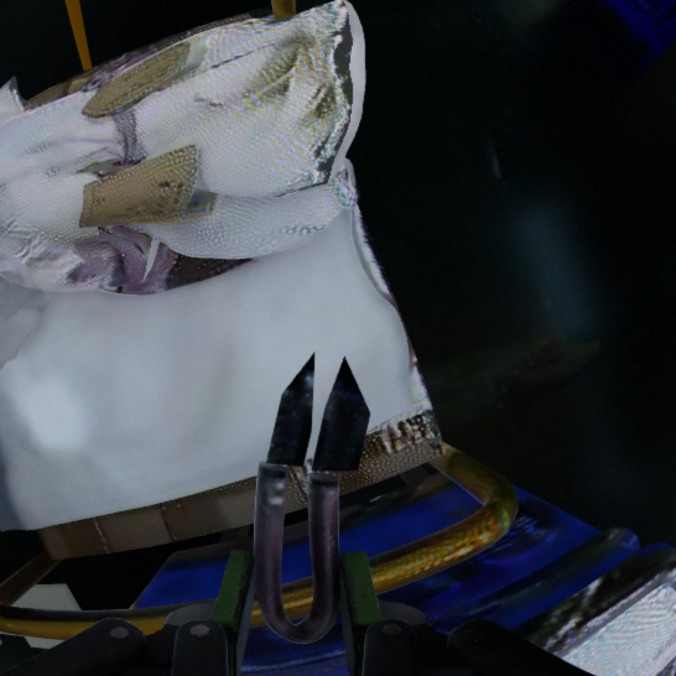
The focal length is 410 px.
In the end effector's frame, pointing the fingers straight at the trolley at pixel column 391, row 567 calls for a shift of 5.9 centimeters to the right and 7.1 centimeters down.
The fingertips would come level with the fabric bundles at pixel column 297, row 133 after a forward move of 16.9 centimeters.
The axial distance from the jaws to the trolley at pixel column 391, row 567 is 10.6 centimeters.
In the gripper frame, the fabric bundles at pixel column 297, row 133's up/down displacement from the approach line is 23.3 centimeters up.
